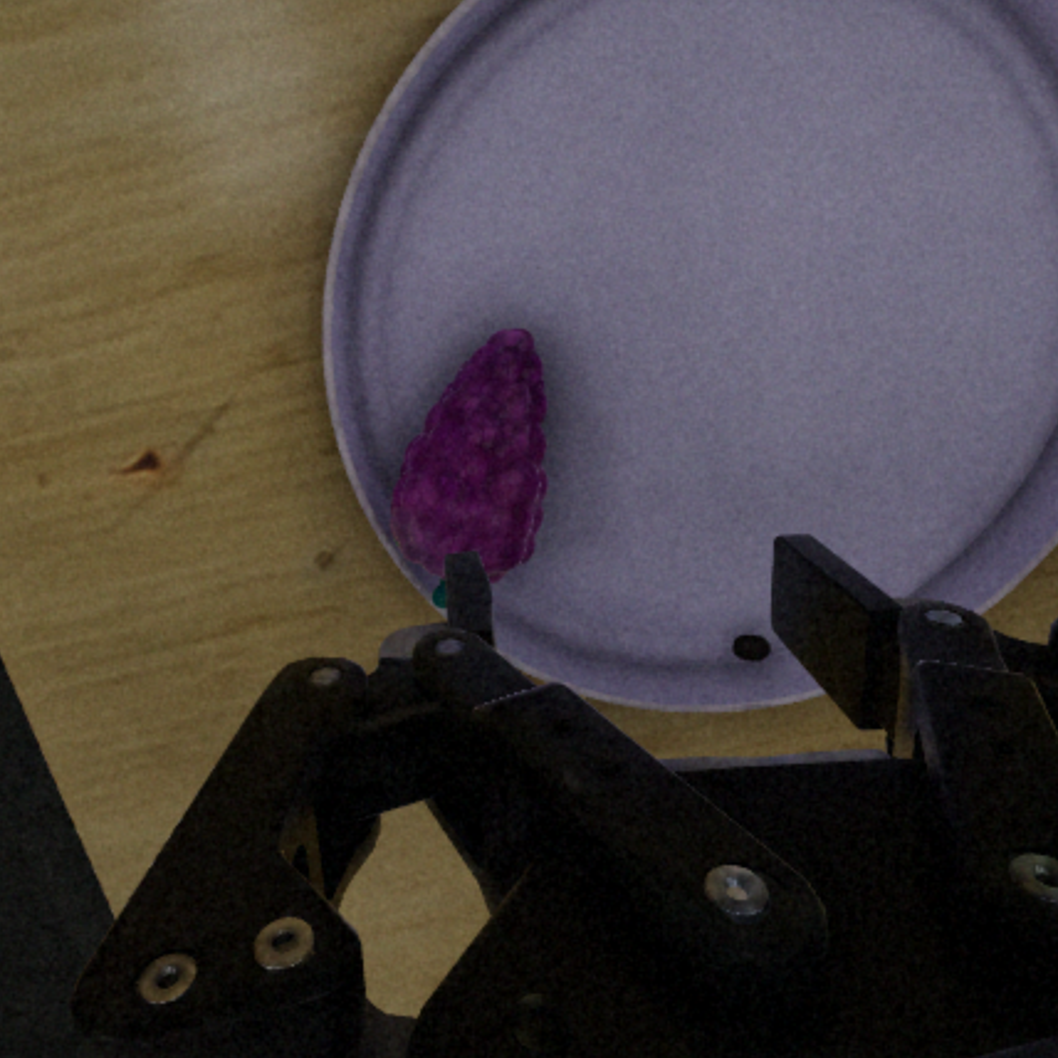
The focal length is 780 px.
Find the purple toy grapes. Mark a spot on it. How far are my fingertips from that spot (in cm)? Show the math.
Where the fingertips would meet: pixel (621, 577), depth ≈ 16.8 cm
Purple toy grapes: pixel (483, 431), depth ≈ 21.9 cm
Ahead = object depth − fingertip depth = 21.9 − 16.8 = 5.1 cm
Right of the fingertips ≈ -2.6 cm
Down from the fingertips ≈ -3.3 cm
Total distance = √(ahead² + right² + down²) = √(5.1² + (-2.6)² + (-3.3)²) = 6.6 cm
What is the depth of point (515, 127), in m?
0.229
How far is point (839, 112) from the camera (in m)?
0.228
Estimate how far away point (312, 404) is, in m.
0.255
